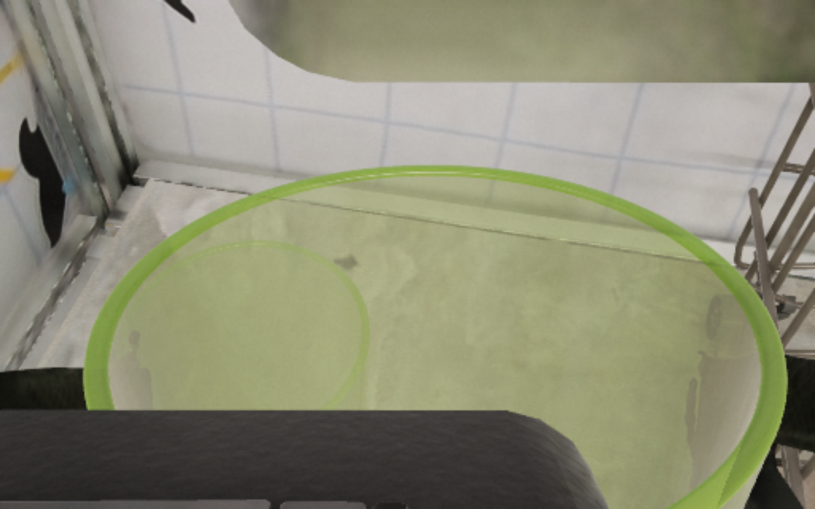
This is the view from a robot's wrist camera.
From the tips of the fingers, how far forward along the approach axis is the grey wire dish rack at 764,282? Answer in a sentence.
In the pointing direction, the distance still to close between the jaws and the grey wire dish rack at 764,282 is 8.8 inches.
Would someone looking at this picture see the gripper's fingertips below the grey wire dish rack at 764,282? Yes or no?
Yes.
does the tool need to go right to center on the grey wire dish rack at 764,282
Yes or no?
yes
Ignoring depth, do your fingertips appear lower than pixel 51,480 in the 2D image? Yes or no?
No.
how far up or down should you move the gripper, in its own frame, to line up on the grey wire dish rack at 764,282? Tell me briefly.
It's 1.7 inches down in the gripper's frame.
